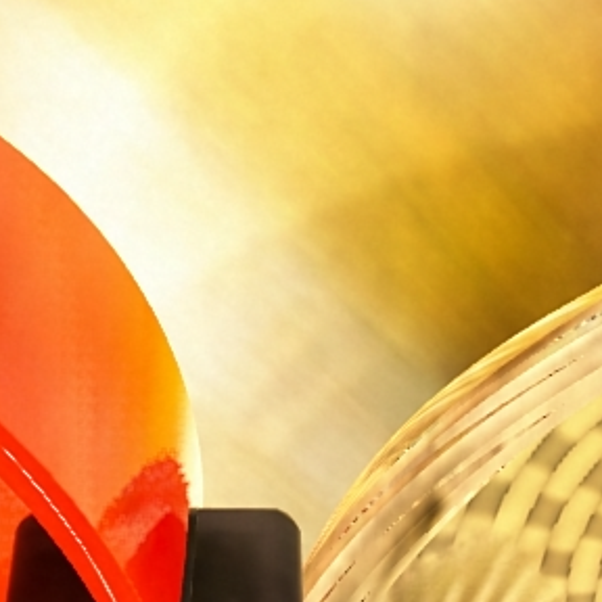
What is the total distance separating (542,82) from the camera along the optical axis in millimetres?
218

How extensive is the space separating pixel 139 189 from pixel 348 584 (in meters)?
0.084

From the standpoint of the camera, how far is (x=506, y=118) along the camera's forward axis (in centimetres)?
21.9

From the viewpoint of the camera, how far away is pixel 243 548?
9.1 cm

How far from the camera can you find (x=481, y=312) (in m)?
0.231

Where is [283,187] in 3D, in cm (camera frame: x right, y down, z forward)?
(-0.3, -1.6, 21.9)

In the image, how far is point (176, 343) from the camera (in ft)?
0.744

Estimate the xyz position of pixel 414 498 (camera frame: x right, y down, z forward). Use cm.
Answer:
(1.1, 1.8, 14.8)

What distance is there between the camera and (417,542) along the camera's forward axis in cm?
15.0

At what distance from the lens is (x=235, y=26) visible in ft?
0.685

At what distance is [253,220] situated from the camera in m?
0.221

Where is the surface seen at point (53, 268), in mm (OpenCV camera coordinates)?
(-15, -2, 95)

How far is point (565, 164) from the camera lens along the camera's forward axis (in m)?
0.223
